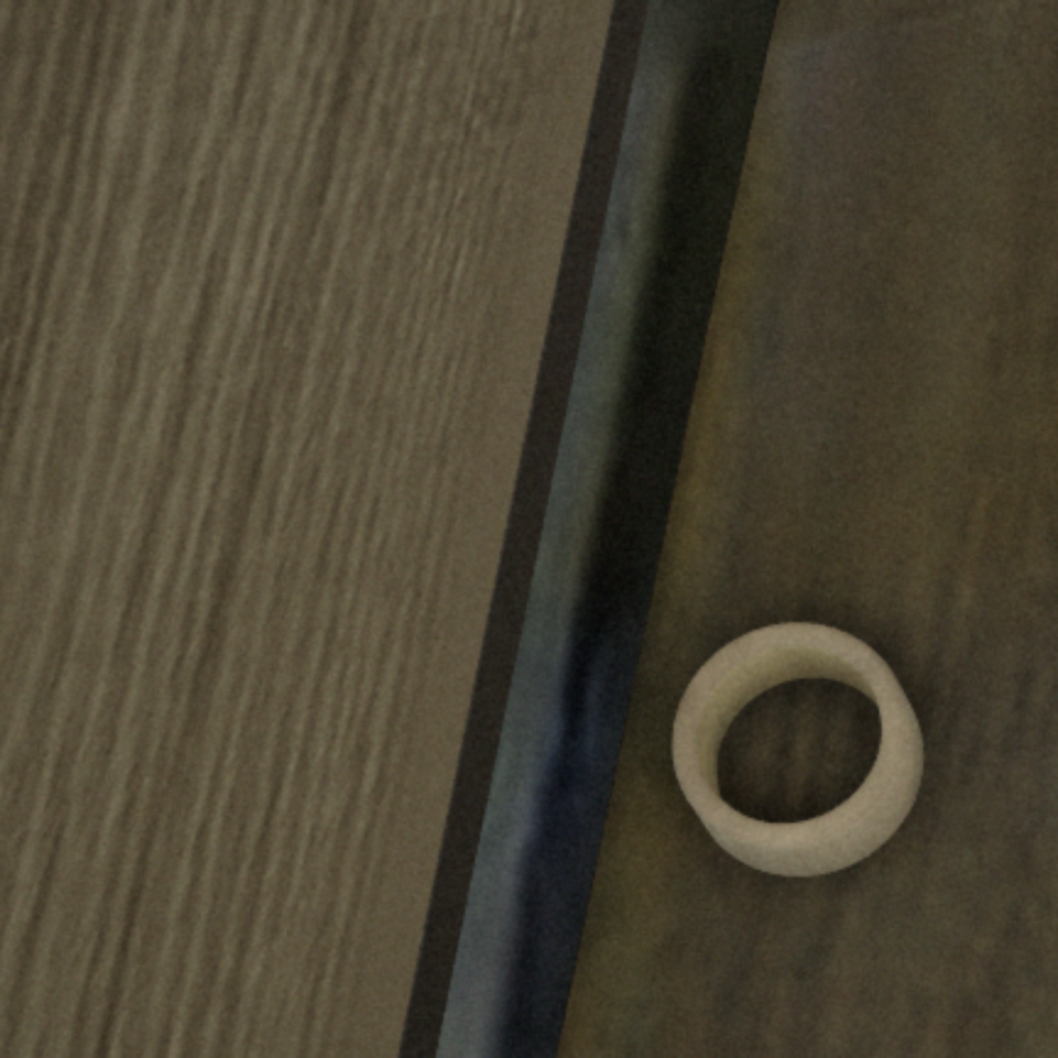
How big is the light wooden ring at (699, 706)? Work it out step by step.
True size ≈ 4.3 cm
Opposite edges: (733, 642), (864, 859)
Apparent size = √((864 − 733)² + (859 − 642)²) = 253 px
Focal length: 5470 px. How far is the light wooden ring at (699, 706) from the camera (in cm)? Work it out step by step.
Distance from the camera = focal length × true size ÷ apparent size = 5470 × 4.3 ÷ 253 = 93.0 cm
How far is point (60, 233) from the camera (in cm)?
84.6
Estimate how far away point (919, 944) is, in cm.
91.1
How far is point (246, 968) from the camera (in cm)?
79.1
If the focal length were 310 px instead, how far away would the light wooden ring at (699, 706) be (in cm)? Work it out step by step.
Distance from the camera = focal length × true size ÷ apparent size = 310 × 4.3 ÷ 253 = 5.3 cm
